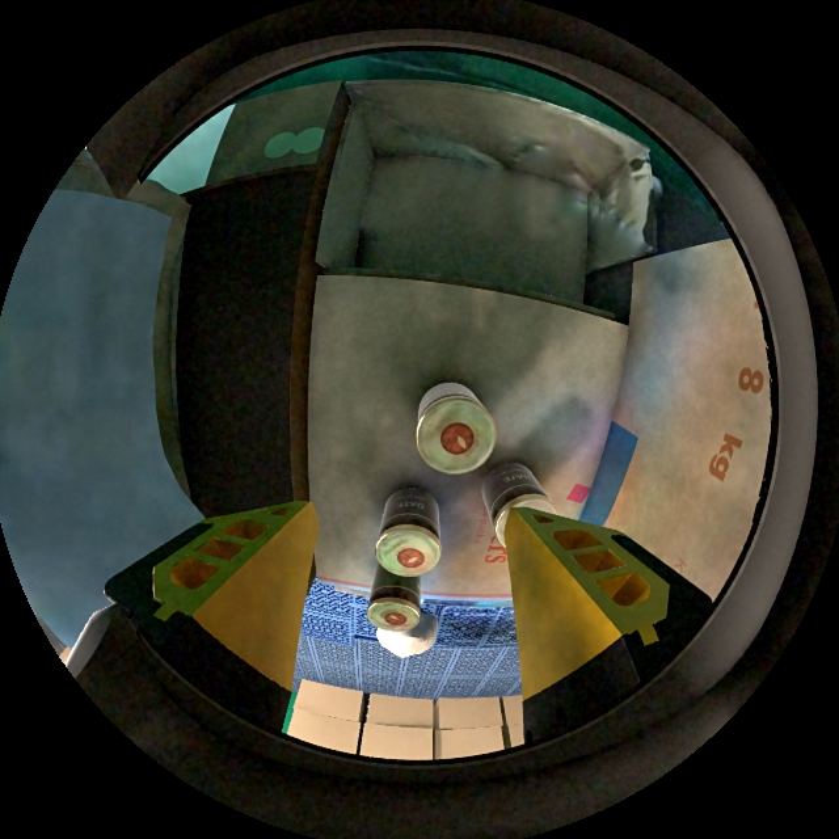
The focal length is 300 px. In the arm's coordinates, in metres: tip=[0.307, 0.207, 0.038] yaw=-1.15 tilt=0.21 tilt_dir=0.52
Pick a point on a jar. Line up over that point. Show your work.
Jar: at (463, 442)
Spot straight below the gripper: (417, 435)
Offset right in the picture ≈ 0.028 m
Offset up in the picture ≈ -0.004 m
Picture right, in the arm's axes = (cos(yaw), sin(yaw)) = (cos(-1.15), sin(-1.15)) = (0.408, -0.913)
Picture up, in the arm's axes = (-sin(yaw), cos(yaw)) = (0.913, 0.408)
Move = offset right × picture right + offset up × picture up = 0.028 × (0.408, -0.913) + (-0.004) × (0.913, 0.408) = (0.008, -0.027) m
Target = tip + move = (0.307, 0.207) + (0.008, -0.027) = (0.315, 0.180) m
Distance to move = √(0.008² + (-0.027)²) = 0.028 m
Lined up before moving (within 0.02 m)? 0.028 ≥ 0.02, so no
